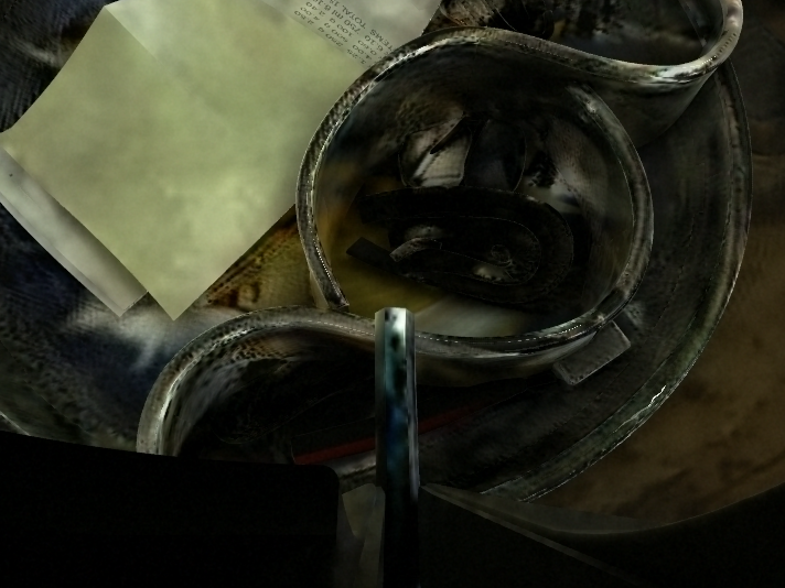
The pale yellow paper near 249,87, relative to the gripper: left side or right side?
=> Easy: left.
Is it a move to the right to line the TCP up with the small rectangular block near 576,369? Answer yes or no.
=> Yes.
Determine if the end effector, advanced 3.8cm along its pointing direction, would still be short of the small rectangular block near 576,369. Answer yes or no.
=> Yes.
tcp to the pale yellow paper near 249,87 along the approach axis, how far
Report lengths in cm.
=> 15.5cm ahead.
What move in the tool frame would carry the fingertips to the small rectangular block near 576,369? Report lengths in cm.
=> It's 5.6cm right, 2.2cm down and 7.2cm forward.
